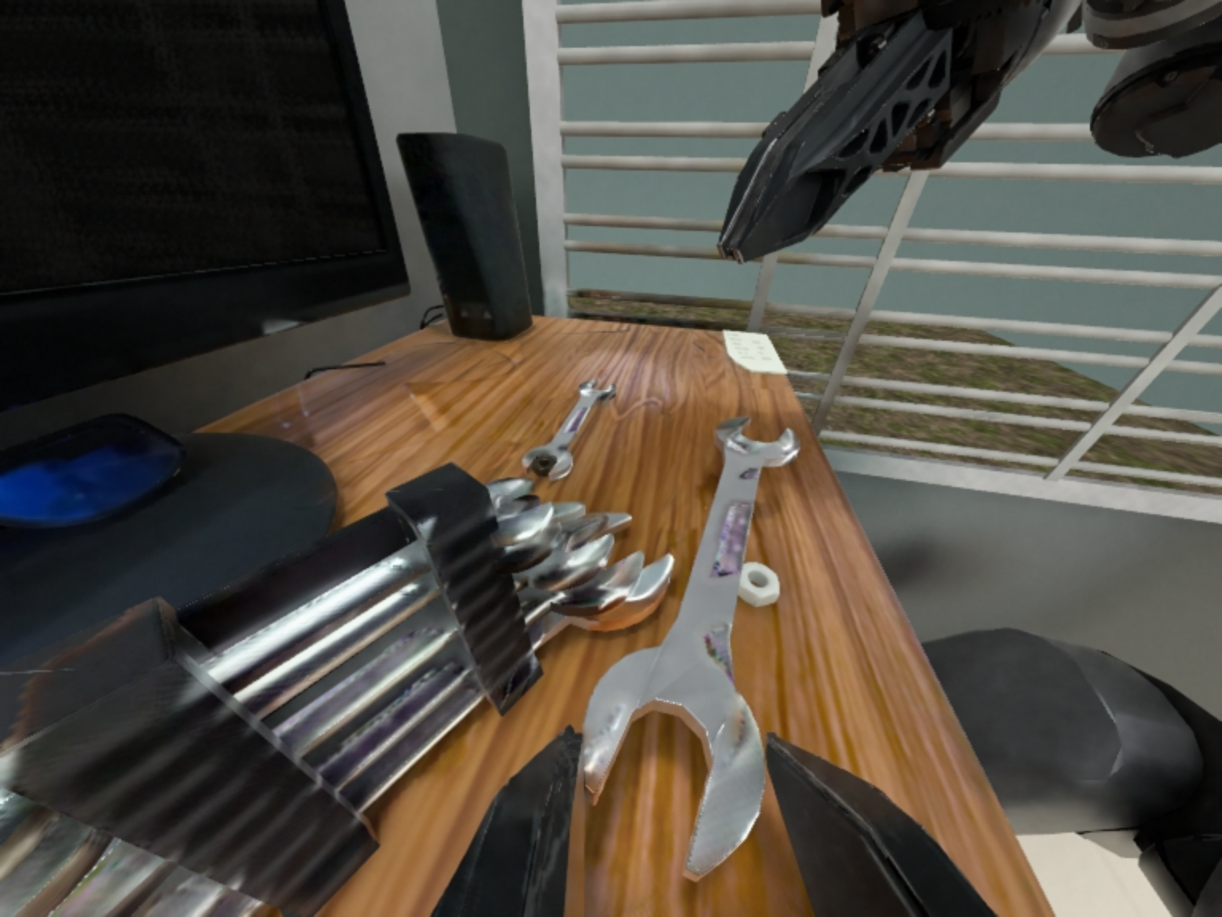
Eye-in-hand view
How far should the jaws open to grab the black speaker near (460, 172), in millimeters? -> 90 millimeters.
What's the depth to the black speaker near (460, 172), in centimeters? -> 29.4 centimeters.
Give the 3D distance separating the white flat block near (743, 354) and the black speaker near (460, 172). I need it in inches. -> 11.6 inches.
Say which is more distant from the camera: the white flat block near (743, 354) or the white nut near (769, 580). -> The white flat block.
